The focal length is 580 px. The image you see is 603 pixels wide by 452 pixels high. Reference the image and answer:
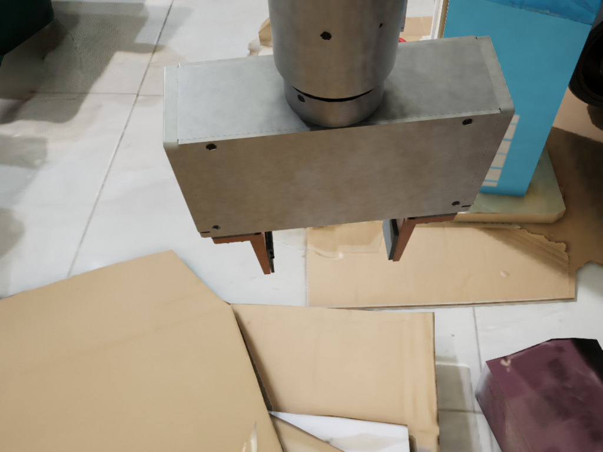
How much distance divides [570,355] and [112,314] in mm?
498

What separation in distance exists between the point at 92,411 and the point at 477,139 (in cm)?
48.8

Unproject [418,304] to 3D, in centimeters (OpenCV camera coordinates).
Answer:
(14.2, 9.5, 70.6)

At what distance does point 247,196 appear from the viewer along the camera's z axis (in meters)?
0.274

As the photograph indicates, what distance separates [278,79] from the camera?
0.248 meters

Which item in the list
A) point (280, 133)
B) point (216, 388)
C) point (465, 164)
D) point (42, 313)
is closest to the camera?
point (280, 133)

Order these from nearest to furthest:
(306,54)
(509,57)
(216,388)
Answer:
(306,54), (216,388), (509,57)

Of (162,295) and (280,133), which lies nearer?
(280,133)

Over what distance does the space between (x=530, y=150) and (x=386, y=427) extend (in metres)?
0.389

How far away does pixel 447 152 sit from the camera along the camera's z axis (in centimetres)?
25.7

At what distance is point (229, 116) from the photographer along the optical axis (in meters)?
0.240

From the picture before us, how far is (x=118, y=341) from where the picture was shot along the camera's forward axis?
648 mm

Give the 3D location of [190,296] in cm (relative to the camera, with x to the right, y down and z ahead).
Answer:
(-13.1, 8.4, 68.7)

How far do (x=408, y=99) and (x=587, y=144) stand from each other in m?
0.729

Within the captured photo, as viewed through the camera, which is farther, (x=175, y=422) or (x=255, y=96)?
(x=175, y=422)

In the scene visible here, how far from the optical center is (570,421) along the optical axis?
0.530m

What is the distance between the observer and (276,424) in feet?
1.752

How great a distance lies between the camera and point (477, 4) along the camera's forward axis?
1.897 feet

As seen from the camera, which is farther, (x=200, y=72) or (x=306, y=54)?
(x=200, y=72)

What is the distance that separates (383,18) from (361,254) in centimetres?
57.8

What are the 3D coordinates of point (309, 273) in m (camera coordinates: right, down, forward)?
(0.010, 0.061, 0.740)

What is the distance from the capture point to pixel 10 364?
635 millimetres

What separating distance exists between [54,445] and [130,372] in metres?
0.097
